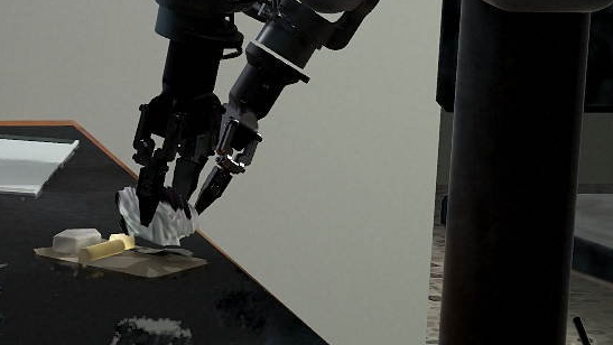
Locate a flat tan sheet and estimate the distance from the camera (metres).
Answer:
[175, 264], 3.306 metres

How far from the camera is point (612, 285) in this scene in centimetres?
469.1

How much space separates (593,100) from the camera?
16.474 ft

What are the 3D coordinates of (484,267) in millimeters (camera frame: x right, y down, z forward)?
(178, 95, 3484)

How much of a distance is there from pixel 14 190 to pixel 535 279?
548 mm

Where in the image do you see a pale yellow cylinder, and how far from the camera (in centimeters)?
(115,246), 333.0 centimeters

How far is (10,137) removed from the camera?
3.865 meters

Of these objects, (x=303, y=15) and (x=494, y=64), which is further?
(x=303, y=15)

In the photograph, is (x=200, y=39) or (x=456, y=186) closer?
(x=200, y=39)

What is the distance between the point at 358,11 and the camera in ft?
12.549

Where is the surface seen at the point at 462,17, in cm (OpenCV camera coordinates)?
(15.6, -15.5, 348.2)

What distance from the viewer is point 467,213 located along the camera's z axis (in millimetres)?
3487

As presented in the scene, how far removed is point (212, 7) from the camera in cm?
314.9

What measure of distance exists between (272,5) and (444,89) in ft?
3.973

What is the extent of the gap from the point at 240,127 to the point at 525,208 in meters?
0.441

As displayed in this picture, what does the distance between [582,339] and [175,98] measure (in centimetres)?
192.5

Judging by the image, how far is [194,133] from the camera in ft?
10.563

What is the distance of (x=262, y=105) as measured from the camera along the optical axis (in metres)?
3.815

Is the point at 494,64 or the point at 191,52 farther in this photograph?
the point at 494,64
